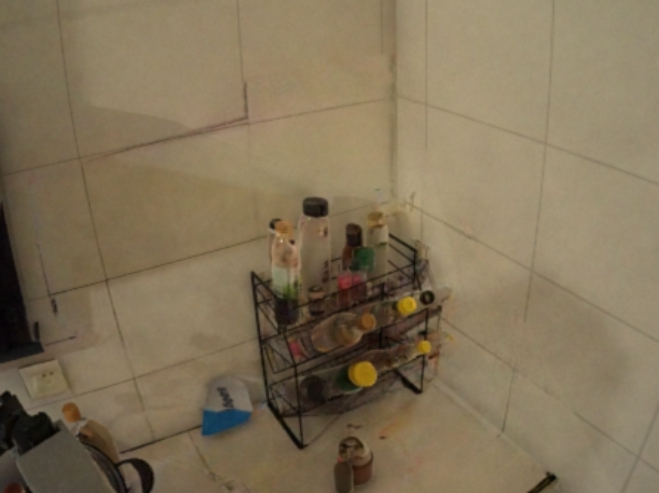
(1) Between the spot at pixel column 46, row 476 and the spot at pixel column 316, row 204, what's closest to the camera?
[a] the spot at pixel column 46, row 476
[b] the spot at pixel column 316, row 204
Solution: a
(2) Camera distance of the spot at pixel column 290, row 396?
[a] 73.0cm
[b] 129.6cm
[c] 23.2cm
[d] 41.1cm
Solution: b
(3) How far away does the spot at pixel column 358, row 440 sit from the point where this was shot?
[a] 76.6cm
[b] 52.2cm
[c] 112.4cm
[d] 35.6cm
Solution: c
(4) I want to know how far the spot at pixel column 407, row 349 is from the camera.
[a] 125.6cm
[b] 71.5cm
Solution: a
